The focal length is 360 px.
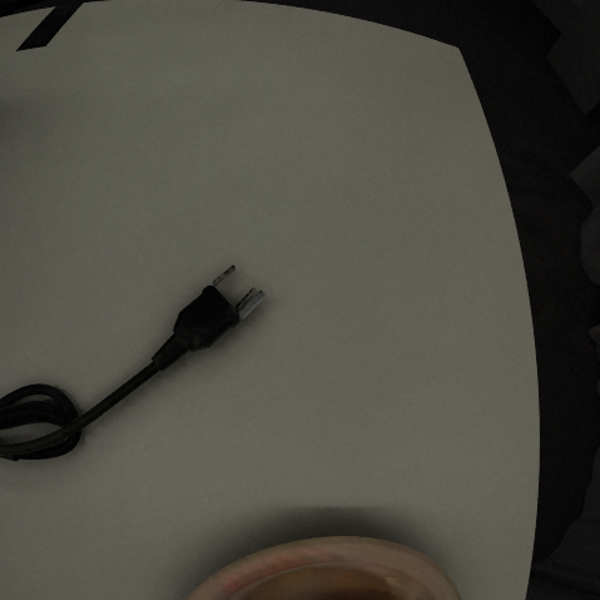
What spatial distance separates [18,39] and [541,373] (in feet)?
5.25

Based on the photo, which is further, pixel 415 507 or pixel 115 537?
pixel 415 507

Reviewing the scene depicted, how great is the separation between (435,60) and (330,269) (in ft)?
1.02

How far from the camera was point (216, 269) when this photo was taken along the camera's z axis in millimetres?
222

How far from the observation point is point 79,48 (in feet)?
0.90

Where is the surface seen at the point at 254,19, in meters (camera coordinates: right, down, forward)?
(-0.054, -0.310, 0.317)

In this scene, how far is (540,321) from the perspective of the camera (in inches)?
45.86

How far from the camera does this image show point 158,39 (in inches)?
11.34

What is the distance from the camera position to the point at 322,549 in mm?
143

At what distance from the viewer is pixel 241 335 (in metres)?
0.21

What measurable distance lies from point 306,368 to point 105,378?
0.394 ft

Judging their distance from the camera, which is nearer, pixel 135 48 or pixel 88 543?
pixel 88 543

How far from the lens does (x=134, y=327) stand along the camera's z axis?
20.3 cm

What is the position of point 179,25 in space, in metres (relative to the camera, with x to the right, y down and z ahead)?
(-0.135, -0.293, 0.299)

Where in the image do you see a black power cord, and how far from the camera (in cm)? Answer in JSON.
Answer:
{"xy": [204, 321], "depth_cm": 19.5}

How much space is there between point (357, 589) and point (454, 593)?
0.191 ft

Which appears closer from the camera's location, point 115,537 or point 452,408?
point 115,537

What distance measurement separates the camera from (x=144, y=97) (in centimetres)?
26.0
